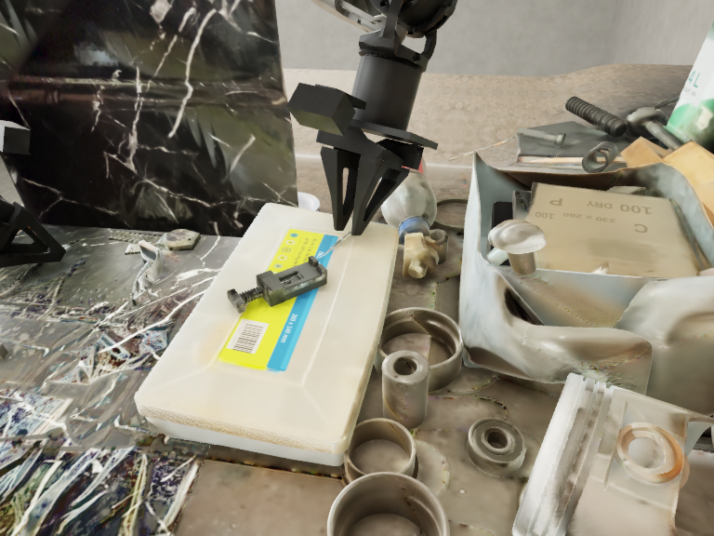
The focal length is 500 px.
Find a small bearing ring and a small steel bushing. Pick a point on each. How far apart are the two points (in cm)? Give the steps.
Small bearing ring: pixel (486, 429), depth ≈ 34.9 cm
Small steel bushing: pixel (408, 371), depth ≈ 36.3 cm
Difference in the image plane ≈ 6.5 cm
Depth difference = 36.3 - 34.9 = 1.4 cm
Straight-line distance = √(difference in the image plane² + depth difference²) = √(6.5² + 1.4²) = 6.6 cm
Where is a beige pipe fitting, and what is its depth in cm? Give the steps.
Pixel: (417, 266)
Edge pixels: (403, 255), (437, 255)
Span in the image = 437 - 403 = 34 px
Real span ≈ 3.5 cm
Depth = focal length · real span / span in the image = 500 · 3.5 / 34 = 51.5 cm
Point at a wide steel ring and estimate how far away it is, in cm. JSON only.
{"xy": [429, 324], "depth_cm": 43.8}
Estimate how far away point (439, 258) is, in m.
0.528
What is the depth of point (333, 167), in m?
0.445
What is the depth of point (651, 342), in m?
0.312
